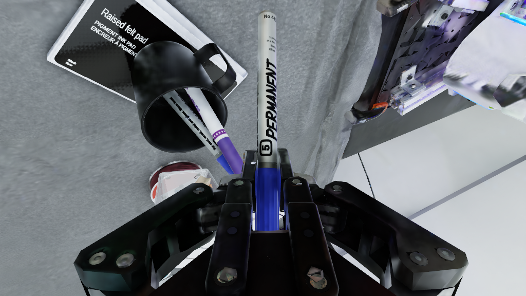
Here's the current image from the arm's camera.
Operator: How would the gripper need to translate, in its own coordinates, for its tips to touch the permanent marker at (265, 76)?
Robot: 0.1 centimeters left, 5.1 centimeters up, 3.2 centimeters forward
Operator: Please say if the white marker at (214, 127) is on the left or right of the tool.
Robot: left
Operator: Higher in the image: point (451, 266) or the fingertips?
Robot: the fingertips
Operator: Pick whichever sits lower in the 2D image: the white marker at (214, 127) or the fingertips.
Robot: the fingertips
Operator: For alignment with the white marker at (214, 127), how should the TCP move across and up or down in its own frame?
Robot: 5.2 centimeters left, 1.2 centimeters down
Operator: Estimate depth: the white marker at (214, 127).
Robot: 27.7 centimeters
